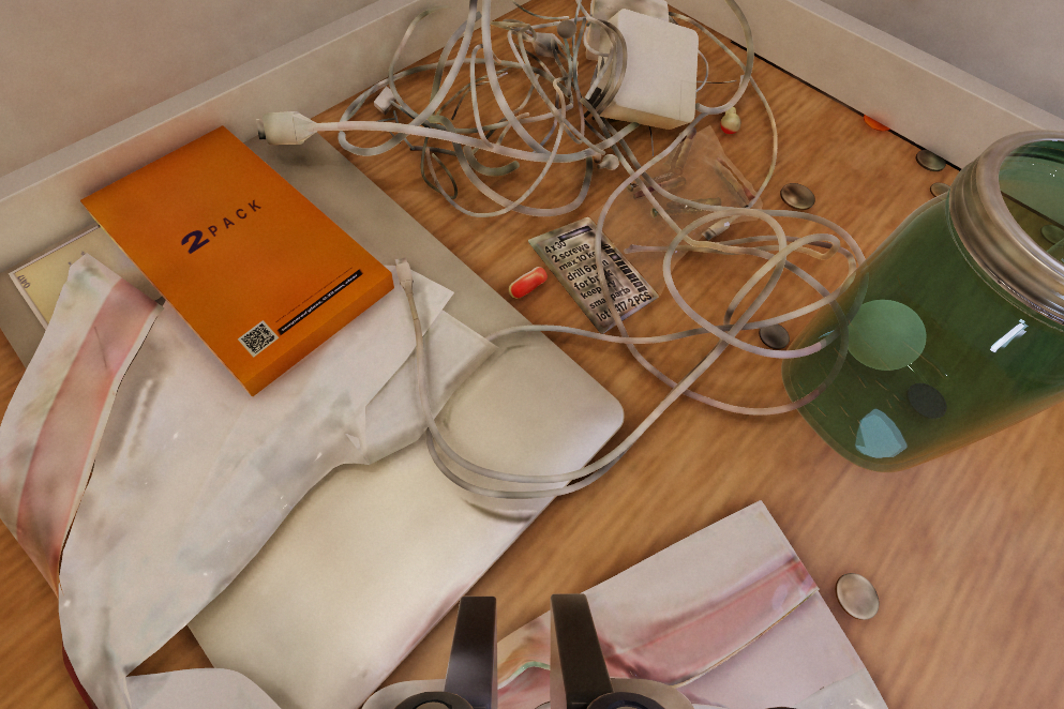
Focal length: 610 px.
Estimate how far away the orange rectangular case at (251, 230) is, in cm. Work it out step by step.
Real size ~ 9.7 cm
Opposite edges: (169, 304), (297, 190)
Apparent size = sqrt((297 - 169)**2 + (304 - 190)**2) = 171 px
Distance = focal length * real size / apparent size = 610 * 9.7 / 171 = 34.6 cm
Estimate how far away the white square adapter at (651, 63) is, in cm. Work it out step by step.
Real size ~ 7.5 cm
Opposite edges: (646, 125), (655, 18)
Apparent size = sqrt((655 - 646)**2 + (125 - 18)**2) = 107 px
Distance = focal length * real size / apparent size = 610 * 7.5 / 107 = 42.8 cm
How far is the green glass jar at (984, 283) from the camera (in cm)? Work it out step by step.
Real size ~ 9.1 cm
Opposite edges: (934, 197), (1055, 405)
Apparent size = sqrt((1055 - 934)**2 + (405 - 197)**2) = 241 px
Distance = focal length * real size / apparent size = 610 * 9.1 / 241 = 23.0 cm
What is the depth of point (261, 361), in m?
0.307
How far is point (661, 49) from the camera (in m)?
0.441
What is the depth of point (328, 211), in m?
0.391
